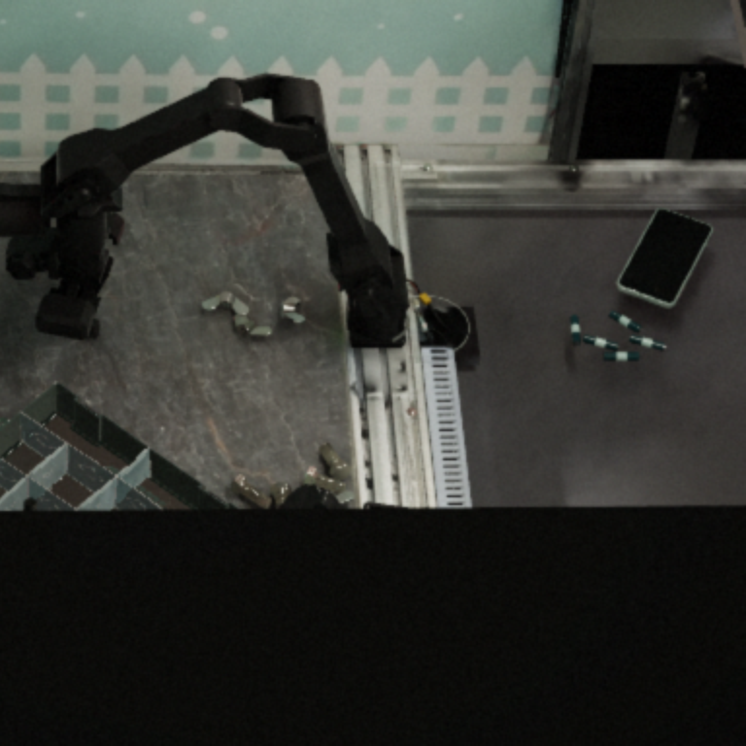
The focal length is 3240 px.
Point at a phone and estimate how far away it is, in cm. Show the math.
Pixel: (675, 243)
Opposite edges: (637, 243), (691, 271)
Size in pixels = sqrt((691 - 637)^2 + (271 - 243)^2) = 61 px
Real size ≈ 7.7 cm
Depth = focal length * real size / size in pixels = 3240 * 7.7 / 61 = 409.0 cm
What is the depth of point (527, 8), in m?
3.905
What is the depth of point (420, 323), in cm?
386.7
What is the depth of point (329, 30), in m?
3.912
